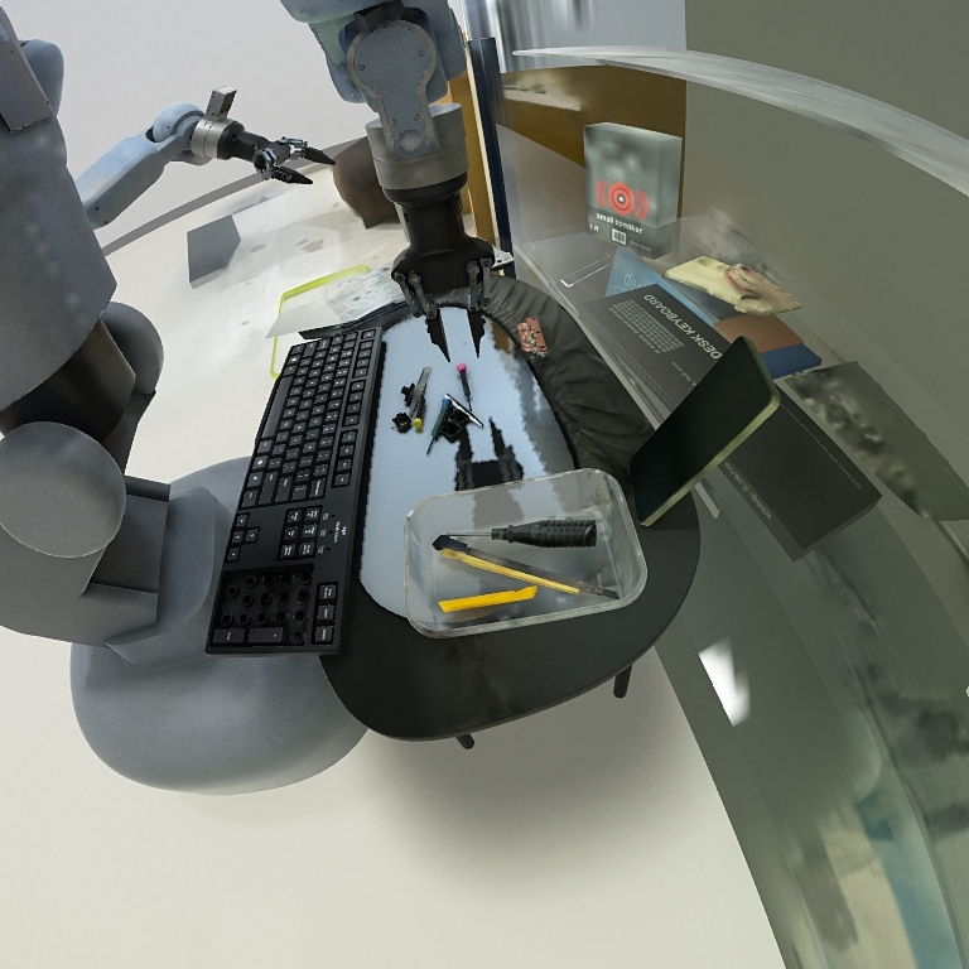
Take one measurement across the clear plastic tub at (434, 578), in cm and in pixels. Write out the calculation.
Actual span ≈ 17.3 cm
Opposite edges: (403, 574), (635, 532)
Span in the image = √((635 − 403)² + (574 − 532)²) = 236 px
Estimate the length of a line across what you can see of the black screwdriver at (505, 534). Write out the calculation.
Actual span ≈ 12.3 cm
Opposite edges: (444, 534), (596, 534)
Span in the image = 596 − 444 = 152 px
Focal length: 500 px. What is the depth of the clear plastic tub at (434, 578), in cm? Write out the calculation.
Distance from the camera = focal length × actual span / span in the image = 500 × 17.3 / 236 = 36.7 cm
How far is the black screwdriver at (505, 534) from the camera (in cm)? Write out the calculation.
Distance from the camera = focal length × actual span / span in the image = 500 × 12.3 / 152 = 40.5 cm
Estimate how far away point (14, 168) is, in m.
0.19
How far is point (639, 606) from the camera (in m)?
0.36
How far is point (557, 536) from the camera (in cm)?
38.1
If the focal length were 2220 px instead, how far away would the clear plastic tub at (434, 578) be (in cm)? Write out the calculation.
Distance from the camera = focal length × actual span / span in the image = 2220 × 17.3 / 236 = 162.7 cm
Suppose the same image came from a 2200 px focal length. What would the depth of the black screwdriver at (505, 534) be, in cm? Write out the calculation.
Distance from the camera = focal length × actual span / span in the image = 2200 × 12.3 / 152 = 178.0 cm
